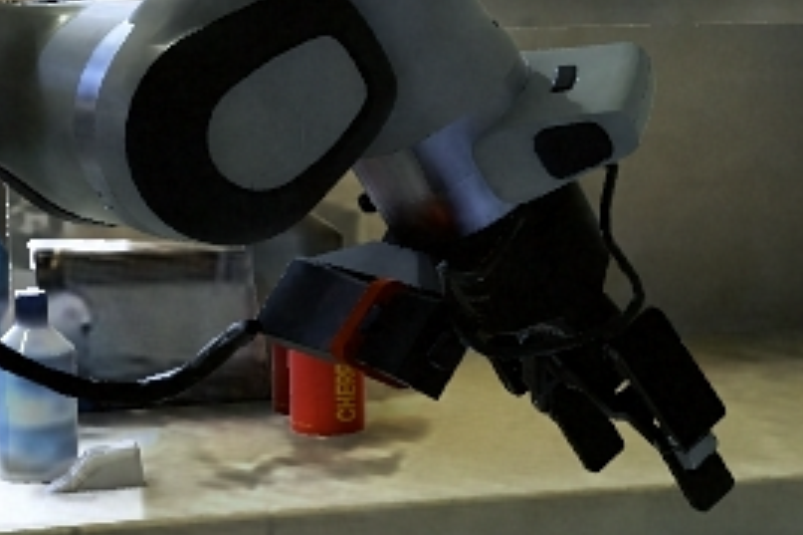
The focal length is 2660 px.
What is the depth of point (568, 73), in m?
1.11
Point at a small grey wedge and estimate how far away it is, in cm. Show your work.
Location: (108, 470)
Endpoints: (63, 475), (142, 462)
Size in pixels = √((142 - 63)² + (475 - 462)²) = 80 px
Actual size ≈ 6.6 cm
Depth = focal length × actual size / size in pixels = 2660 × 6.6 / 80 = 219.4 cm
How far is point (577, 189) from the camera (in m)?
1.15
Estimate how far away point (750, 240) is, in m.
2.79
